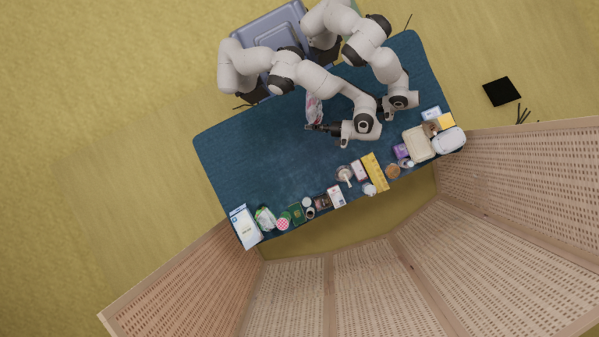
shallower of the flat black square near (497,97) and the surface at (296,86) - The surface at (296,86)
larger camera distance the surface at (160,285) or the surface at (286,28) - The surface at (286,28)
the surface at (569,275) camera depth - 1.17 metres
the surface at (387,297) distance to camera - 1.72 metres
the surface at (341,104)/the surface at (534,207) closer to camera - The surface at (534,207)
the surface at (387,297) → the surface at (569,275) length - 0.78 metres
